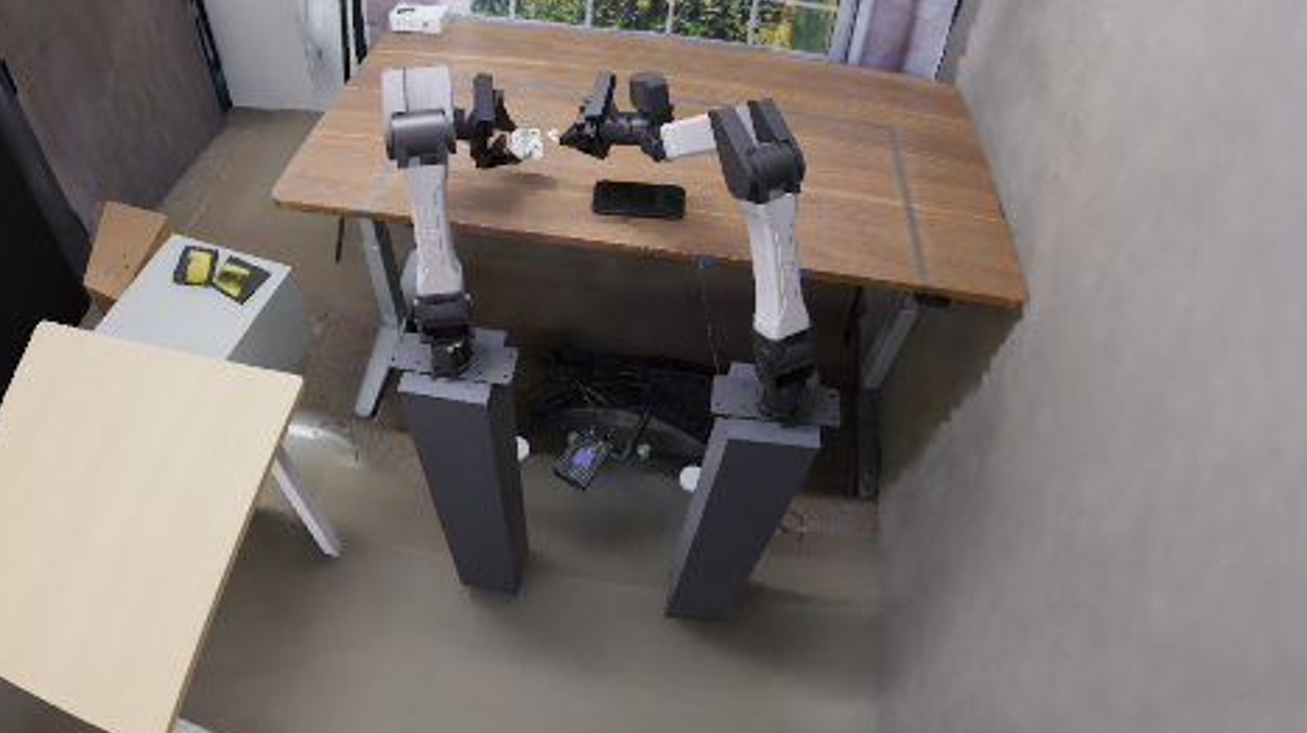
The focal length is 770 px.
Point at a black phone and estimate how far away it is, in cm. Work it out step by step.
Pixel: (633, 200)
Edge pixels: (593, 196), (685, 203)
Size in the image = sqrt((685 - 593)^2 + (203 - 196)^2) = 92 px
Actual size ≈ 16.9 cm
Depth = focal length * actual size / size in the image = 770 * 16.9 / 92 = 141.4 cm
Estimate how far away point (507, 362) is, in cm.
117.6
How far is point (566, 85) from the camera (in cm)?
170.7
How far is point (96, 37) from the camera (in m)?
2.231
